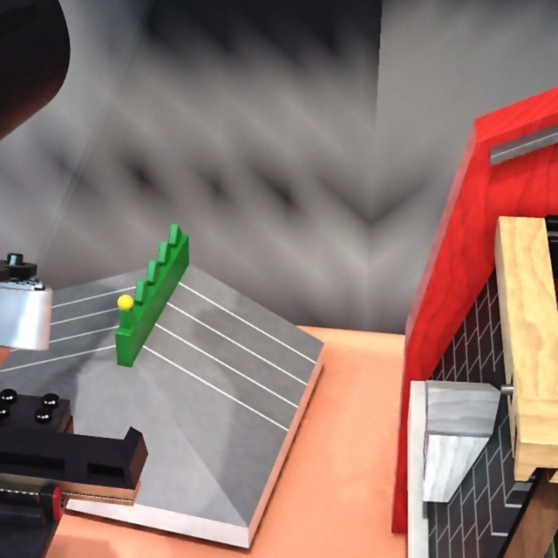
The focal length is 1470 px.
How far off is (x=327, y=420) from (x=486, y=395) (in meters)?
0.179

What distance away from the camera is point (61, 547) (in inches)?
21.17

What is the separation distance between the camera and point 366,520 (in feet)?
1.804

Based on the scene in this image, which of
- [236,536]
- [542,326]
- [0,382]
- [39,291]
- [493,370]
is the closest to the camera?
[542,326]

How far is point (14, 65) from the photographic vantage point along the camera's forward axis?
0.410 meters

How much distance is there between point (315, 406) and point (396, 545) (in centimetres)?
8.1

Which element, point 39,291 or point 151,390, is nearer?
point 39,291

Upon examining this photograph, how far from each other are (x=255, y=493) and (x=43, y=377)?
9.8 centimetres

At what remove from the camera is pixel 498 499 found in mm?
396

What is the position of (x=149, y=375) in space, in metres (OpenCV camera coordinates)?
(-0.049, 0.036, 0.552)

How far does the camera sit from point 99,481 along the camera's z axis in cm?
41.5

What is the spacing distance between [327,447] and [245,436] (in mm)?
43

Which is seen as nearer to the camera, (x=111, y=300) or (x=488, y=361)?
(x=488, y=361)

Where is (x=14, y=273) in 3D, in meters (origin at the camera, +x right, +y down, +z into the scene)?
(-0.088, -0.002, 0.489)

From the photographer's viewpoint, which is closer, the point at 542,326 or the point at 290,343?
the point at 542,326

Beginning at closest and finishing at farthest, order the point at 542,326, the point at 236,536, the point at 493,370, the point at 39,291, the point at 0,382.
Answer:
the point at 542,326 < the point at 493,370 < the point at 39,291 < the point at 236,536 < the point at 0,382

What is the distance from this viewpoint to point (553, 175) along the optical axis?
445 mm

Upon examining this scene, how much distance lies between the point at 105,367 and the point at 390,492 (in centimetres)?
11.9

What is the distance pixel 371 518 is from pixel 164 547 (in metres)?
0.078

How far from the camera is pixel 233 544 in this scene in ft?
1.744

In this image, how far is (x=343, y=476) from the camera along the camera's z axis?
0.569 metres

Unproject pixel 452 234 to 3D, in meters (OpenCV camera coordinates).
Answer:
(0.055, -0.014, 0.461)

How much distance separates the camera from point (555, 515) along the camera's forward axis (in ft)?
1.290
